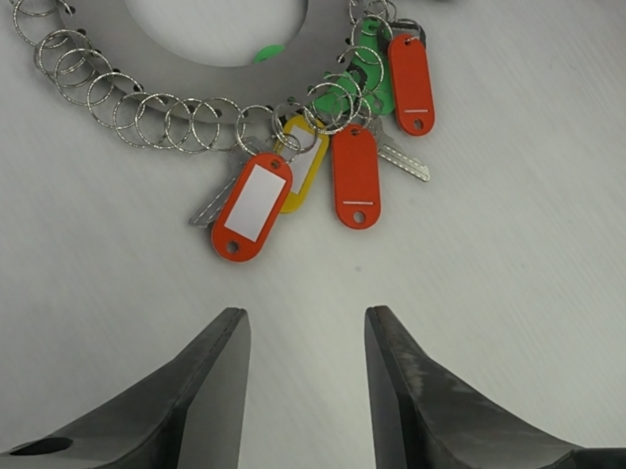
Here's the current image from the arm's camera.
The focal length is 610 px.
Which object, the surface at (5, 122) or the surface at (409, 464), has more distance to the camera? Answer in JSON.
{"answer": "surface at (5, 122)"}

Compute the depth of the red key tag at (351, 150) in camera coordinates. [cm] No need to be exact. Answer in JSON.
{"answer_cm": 28}

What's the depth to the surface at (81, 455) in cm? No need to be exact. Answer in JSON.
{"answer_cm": 7}

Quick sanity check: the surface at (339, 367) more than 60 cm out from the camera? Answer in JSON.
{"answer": false}

